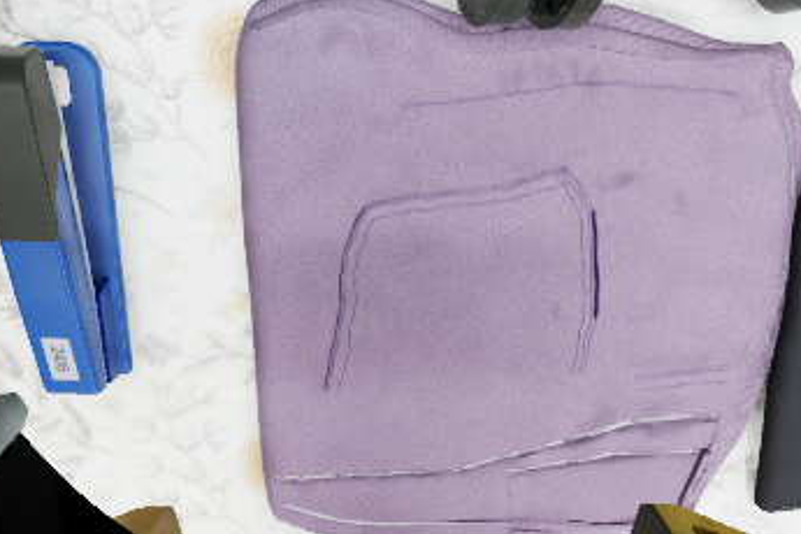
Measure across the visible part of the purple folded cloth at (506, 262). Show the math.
Real span ≈ 25.8 cm
Edge pixels: (246, 262), (789, 262)
Span in pixels = 789 − 246 = 543 px
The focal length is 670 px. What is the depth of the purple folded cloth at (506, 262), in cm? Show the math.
Depth = focal length × real span / span in pixels = 670 × 25.8 / 543 = 31.8 cm
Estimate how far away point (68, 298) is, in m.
0.284
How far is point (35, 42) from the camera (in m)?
0.283
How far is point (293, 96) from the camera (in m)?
0.293
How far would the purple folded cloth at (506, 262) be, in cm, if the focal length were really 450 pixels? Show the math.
Depth = focal length × real span / span in pixels = 450 × 25.8 / 543 = 21.4 cm
